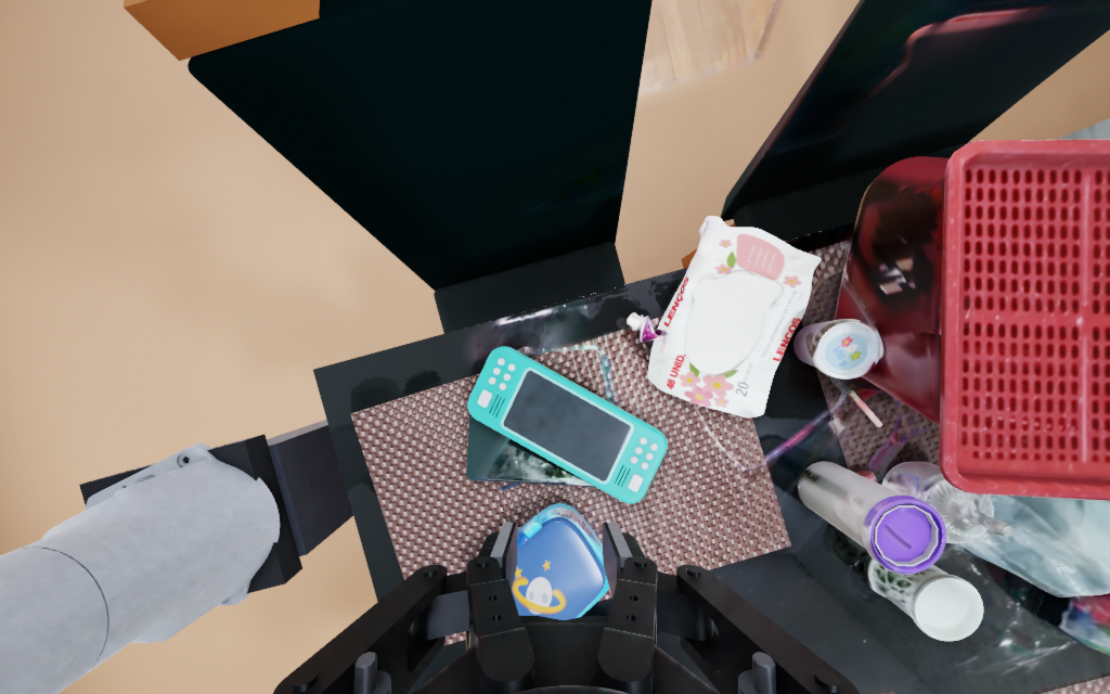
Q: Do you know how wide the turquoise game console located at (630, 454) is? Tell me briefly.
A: The turquoise game console located at (630, 454): about 87 mm.
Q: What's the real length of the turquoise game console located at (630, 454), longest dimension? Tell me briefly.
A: Around 220 mm, longest side.
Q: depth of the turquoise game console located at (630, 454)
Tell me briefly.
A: The camera is 382 mm from the turquoise game console located at (630, 454).
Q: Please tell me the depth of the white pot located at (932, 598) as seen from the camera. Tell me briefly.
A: Looks like 381 mm.
